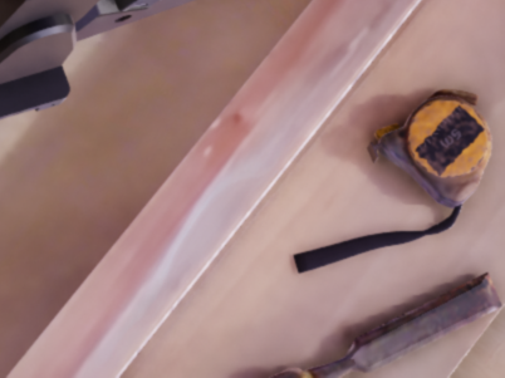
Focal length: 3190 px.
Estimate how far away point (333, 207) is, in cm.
191.3
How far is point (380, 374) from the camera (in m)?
1.89
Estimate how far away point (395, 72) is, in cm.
193.3
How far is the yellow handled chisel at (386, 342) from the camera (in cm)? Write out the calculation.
True size ≈ 2.3 cm
Edge pixels: (379, 326), (395, 360)
Size in the image = √((395 - 379)² + (360 - 326)²) = 38 px
Depth = focal length · true size / size in the image = 3190 · 2.3 / 38 = 193.1 cm
